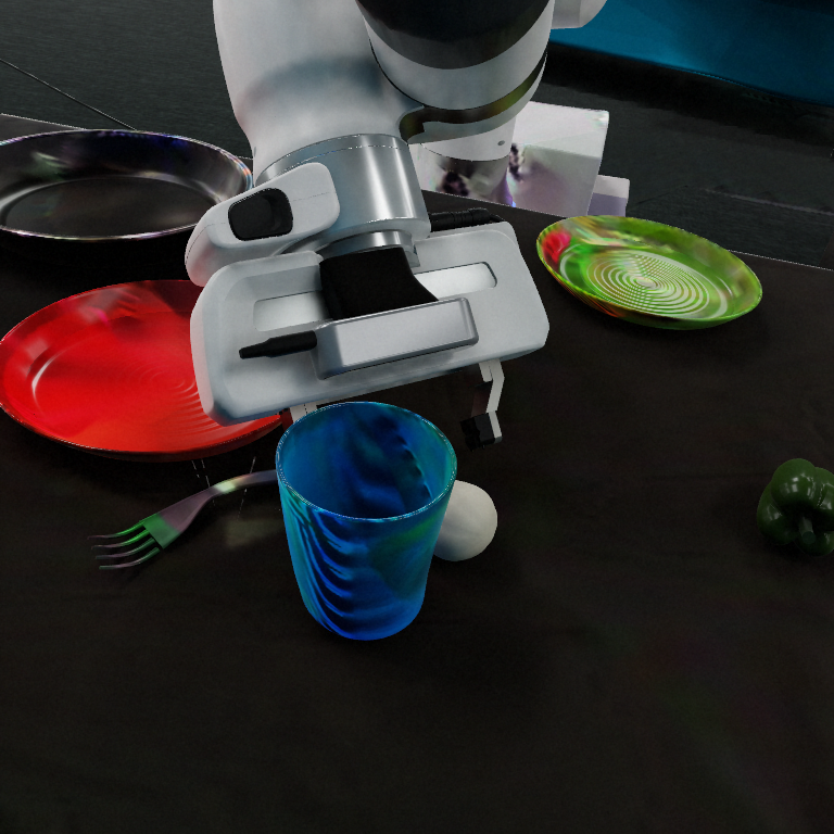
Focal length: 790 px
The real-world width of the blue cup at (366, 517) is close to 0.067 m.
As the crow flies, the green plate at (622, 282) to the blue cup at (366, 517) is 0.379 m.
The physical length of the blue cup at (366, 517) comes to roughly 0.102 m.
